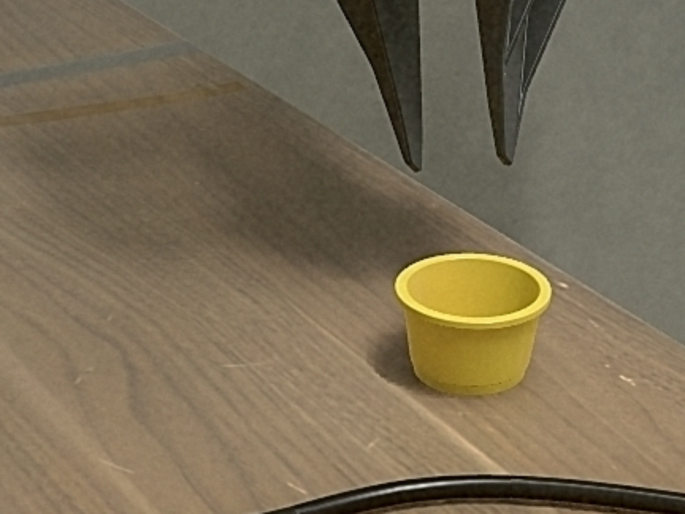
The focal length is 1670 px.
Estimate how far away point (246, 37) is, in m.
1.160
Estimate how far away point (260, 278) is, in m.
0.658
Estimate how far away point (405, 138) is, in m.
0.603
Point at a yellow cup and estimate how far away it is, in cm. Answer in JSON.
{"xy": [444, 300], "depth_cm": 60.7}
